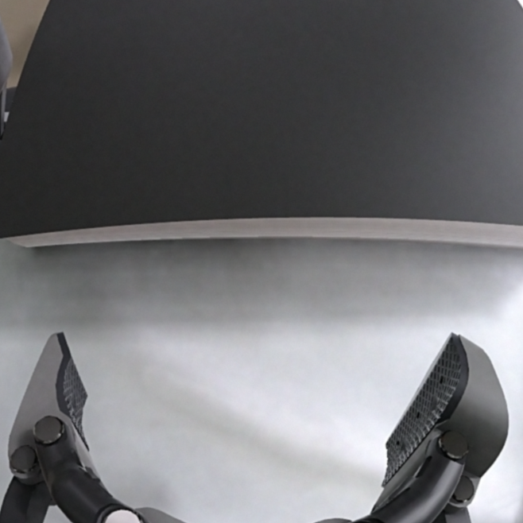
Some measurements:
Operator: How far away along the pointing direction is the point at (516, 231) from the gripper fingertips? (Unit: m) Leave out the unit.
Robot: 0.075
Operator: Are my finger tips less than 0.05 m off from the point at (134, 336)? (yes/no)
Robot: No.
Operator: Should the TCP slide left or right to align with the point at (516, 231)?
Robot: right
